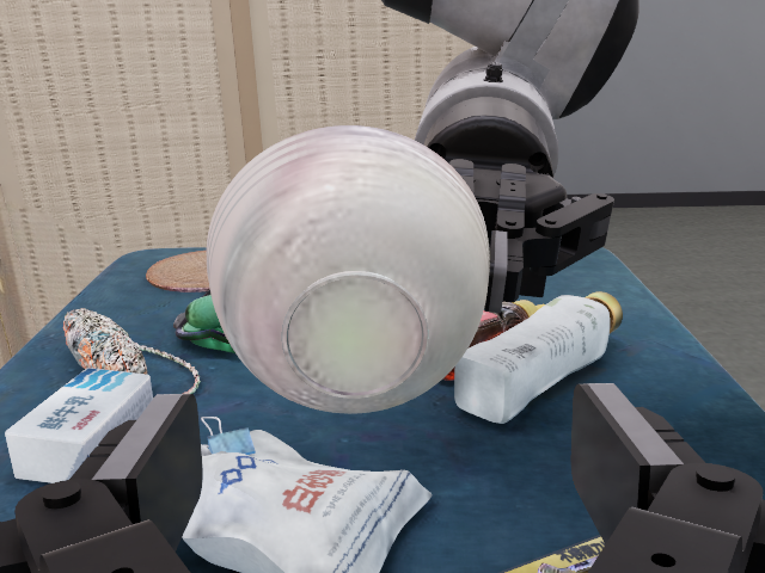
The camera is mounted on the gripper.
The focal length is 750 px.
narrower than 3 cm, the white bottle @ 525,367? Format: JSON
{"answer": false}

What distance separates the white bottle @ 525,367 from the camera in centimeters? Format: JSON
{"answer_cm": 61.5}

